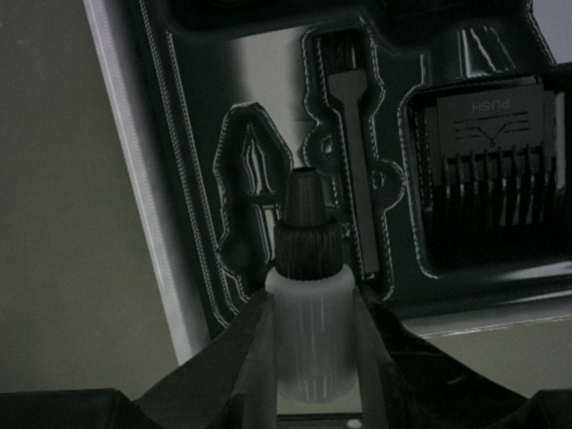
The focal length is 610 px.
1. Range to the small white oil bottle near column 323, row 325, in inches?
5.3 inches
2. Distance of the black comb attachment near column 452, row 125 from the lens, in inches?
7.7 inches
3. Based on this photo, what's the distance between the black comb attachment near column 452, row 125 and the small black cleaning brush near column 351, row 84, in inches?
1.4 inches
4. Give me the range from the camera to the small black cleaning brush near column 351, row 84. I need it in inches.
7.3 inches
